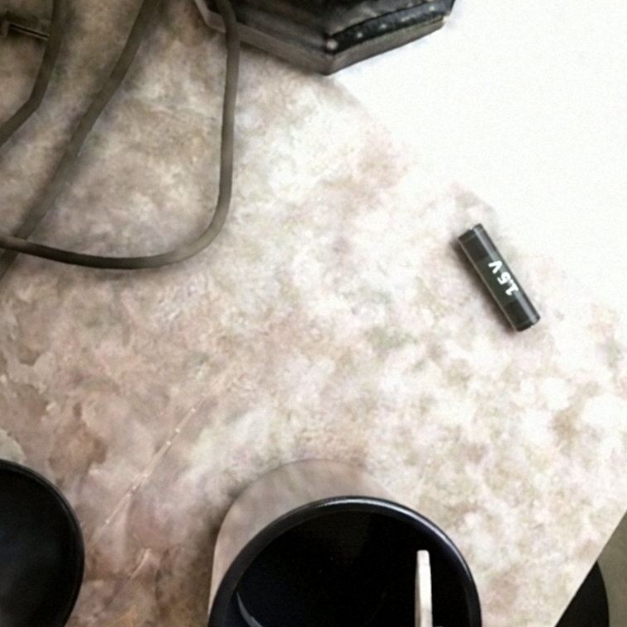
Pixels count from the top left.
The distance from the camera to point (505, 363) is 36.4 cm.
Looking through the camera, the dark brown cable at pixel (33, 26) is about 33.7 cm away.
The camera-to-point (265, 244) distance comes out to 35.4 cm.
